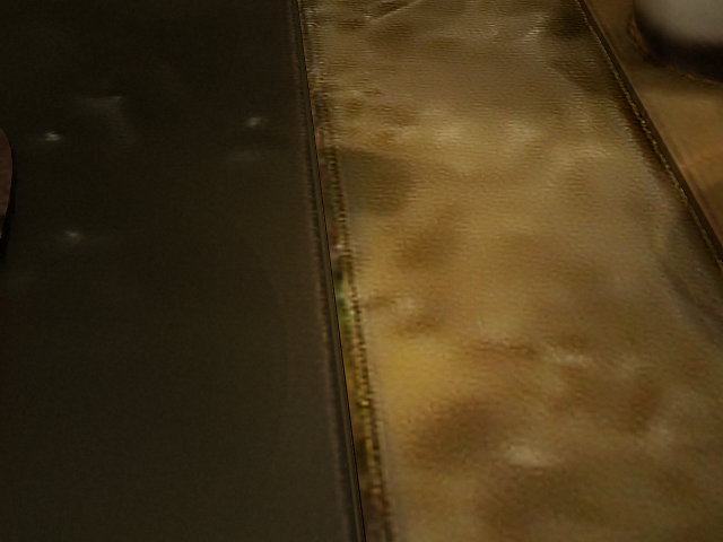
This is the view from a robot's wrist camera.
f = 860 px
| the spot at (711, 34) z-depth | 31.7 centimetres. |
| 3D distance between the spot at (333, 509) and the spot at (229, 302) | 7.3 centimetres. |
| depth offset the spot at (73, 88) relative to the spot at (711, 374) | 8.8 centimetres. |
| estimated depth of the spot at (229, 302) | 24.6 centimetres. |
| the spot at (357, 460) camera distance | 21.6 centimetres. |
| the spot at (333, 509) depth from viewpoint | 19.9 centimetres. |
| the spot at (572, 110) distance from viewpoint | 32.9 centimetres. |
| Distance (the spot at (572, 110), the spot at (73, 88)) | 18.8 centimetres. |
